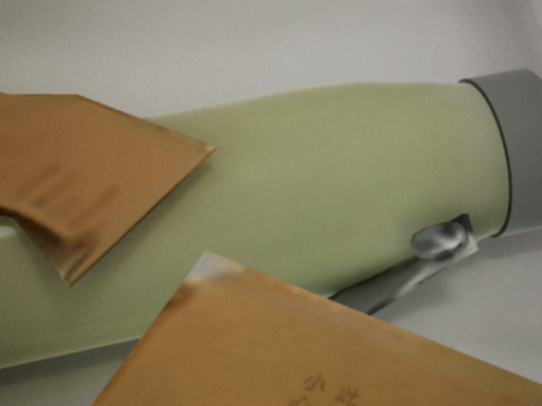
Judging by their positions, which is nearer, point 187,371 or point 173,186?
point 187,371

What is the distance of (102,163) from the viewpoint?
0.501 metres

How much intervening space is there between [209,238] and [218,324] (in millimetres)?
247

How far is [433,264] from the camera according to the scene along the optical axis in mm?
528

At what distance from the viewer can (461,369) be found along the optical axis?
25.5 cm

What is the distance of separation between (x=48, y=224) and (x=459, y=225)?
11.7 centimetres

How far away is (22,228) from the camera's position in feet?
1.592

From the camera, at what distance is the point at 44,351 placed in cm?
51.2

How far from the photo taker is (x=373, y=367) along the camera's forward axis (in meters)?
0.254

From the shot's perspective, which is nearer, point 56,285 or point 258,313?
point 258,313

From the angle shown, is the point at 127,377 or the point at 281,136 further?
the point at 281,136

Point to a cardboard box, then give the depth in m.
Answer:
[85, 192], 0.494 m

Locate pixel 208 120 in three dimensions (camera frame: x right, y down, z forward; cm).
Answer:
(-1.8, -2.3, 52.2)

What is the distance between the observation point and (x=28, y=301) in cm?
49.6

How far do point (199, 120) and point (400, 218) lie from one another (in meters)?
0.063

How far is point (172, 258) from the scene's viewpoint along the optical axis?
1.656ft

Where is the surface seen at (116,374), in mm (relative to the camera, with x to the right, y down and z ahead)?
(-21, 23, 252)
